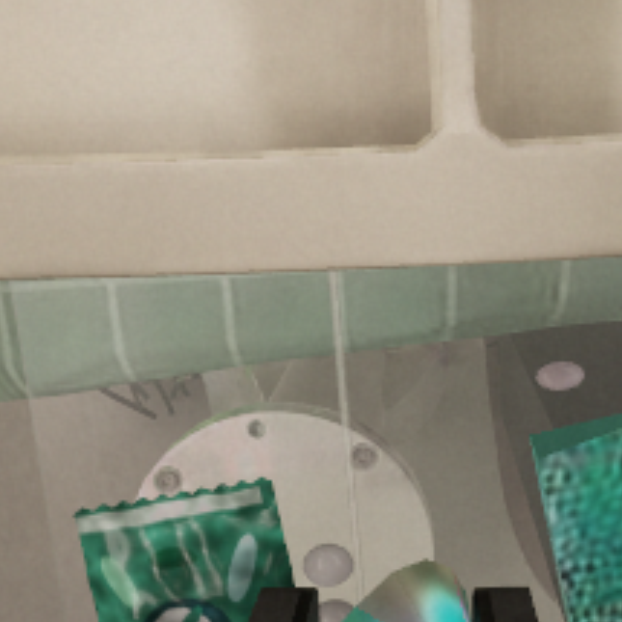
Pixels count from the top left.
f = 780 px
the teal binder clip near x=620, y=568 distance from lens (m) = 0.129
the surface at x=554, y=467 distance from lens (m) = 0.124
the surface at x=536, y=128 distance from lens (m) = 0.066
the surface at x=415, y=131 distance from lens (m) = 0.067
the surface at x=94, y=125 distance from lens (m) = 0.071
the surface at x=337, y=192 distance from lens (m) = 0.041
